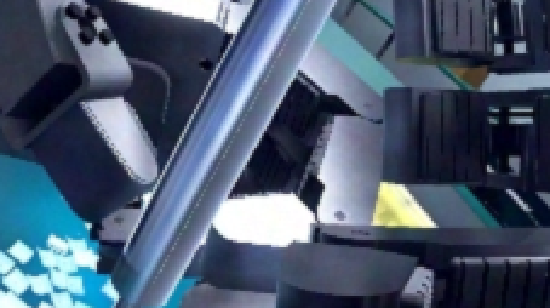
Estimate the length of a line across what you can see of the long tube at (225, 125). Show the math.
True span ≈ 1.5 cm
Edges: (194, 109), (257, 142)
Span in pixels = √((257 − 194)² + (142 − 109)²) = 71 px
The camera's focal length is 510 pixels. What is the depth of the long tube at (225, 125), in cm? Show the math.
Depth = focal length × true span / span in pixels = 510 × 1.5 / 71 = 10.8 cm
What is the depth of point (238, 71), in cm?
10.4
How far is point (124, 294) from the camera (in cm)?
11.7
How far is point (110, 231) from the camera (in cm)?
17.7
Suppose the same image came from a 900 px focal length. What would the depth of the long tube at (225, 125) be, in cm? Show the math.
Depth = focal length × true span / span in pixels = 900 × 1.5 / 71 = 19.0 cm
